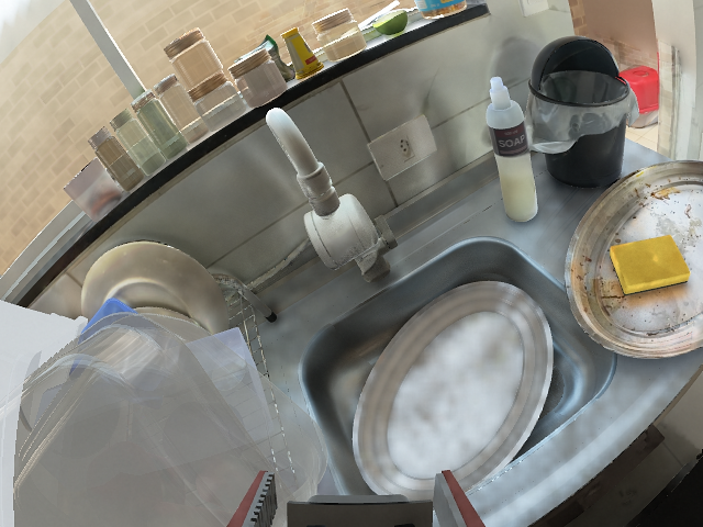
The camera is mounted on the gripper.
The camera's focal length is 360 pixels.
[request] closest to cam between the dish rack @ (263, 310) and the green jar @ (167, 138)?
[reply] The green jar
[request] the black waste bin @ (595, 144) further than 47 in from cam
(Y/N)
[reply] N
[request] Range to the short wide jar @ (263, 83)? No need to be exact.
[reply] 18 in
[request] The point at (512, 432) vs the point at (415, 311), which is nearer the lens?
[reply] The point at (512, 432)
[request] How much depth separates the point at (465, 408) from the point at (455, 329)? No need to be exact.
[reply] 4 in
[request] How far does the camera sit from the point at (649, 225)? No need to be exact.
[reply] 18 in
[request] What is the distance between the camera and the point at (457, 172)? No need to be exact.
[reply] 27 in
